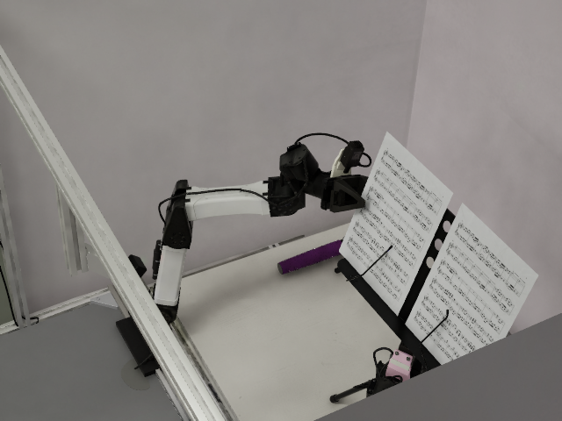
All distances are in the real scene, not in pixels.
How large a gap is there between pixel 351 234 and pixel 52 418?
82.9 cm

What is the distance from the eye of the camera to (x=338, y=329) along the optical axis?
2.757 meters

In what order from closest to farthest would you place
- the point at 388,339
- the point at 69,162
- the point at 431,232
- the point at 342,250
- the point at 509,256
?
the point at 69,162 → the point at 509,256 → the point at 431,232 → the point at 342,250 → the point at 388,339

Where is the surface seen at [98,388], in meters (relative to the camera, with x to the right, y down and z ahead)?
(-0.426, 0.418, 2.597)

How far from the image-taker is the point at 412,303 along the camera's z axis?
215.0 centimetres

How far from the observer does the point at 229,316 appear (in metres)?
2.778

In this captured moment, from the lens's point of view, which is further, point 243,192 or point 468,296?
point 243,192

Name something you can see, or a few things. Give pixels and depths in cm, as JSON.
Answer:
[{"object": "black music stand", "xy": [427, 362], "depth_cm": 209.6}, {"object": "sheet music page", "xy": [393, 189], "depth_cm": 216.1}, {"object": "purple glitter microphone", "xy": [316, 257], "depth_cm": 289.8}]

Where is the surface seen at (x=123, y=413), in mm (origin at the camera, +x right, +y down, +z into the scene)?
(-361, 466, 2547)

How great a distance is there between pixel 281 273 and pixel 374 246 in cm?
69.3

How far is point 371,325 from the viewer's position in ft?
9.086

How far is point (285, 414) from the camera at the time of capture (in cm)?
255.8

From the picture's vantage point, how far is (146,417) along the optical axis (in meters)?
2.542

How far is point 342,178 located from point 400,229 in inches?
7.24

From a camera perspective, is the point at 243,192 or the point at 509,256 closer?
the point at 509,256

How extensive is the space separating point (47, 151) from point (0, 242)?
84.2 centimetres

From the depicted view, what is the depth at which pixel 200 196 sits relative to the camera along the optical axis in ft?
7.796

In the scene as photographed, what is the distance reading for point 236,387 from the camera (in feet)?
8.571
